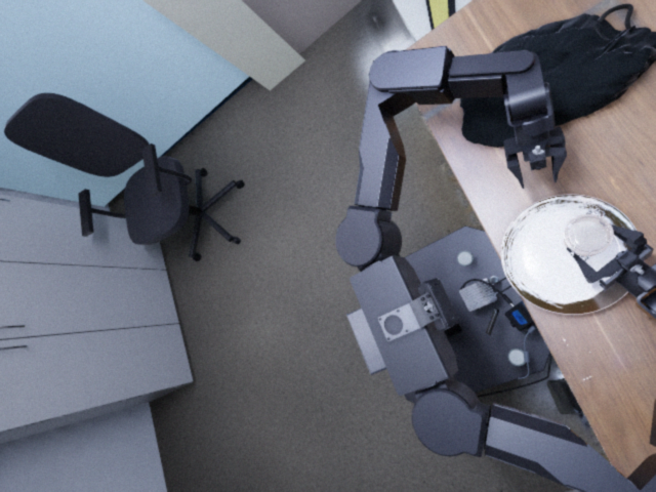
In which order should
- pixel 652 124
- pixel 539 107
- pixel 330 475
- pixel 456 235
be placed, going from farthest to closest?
1. pixel 330 475
2. pixel 456 235
3. pixel 652 124
4. pixel 539 107

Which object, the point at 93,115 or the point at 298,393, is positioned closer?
the point at 93,115

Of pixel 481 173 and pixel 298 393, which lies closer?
pixel 481 173

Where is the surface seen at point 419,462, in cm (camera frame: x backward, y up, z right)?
(-180.9, -101.5, 42.9)

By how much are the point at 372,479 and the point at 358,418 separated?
285 mm

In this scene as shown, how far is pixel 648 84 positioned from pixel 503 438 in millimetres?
784

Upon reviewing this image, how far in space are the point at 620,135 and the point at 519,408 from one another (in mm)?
1235

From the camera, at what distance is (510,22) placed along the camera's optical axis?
96.5 cm

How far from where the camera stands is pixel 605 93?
2.657 ft

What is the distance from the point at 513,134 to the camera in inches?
35.88

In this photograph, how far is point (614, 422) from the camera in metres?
0.788

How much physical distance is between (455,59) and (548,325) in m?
0.604

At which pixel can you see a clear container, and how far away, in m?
[580, 232], 0.743 m

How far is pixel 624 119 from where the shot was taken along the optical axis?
2.723 ft

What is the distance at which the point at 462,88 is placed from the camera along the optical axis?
78.1cm

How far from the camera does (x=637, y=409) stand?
0.773 m

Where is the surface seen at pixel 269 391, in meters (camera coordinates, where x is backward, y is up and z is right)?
(-2.266, -0.851, -0.346)

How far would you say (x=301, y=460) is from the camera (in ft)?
6.938
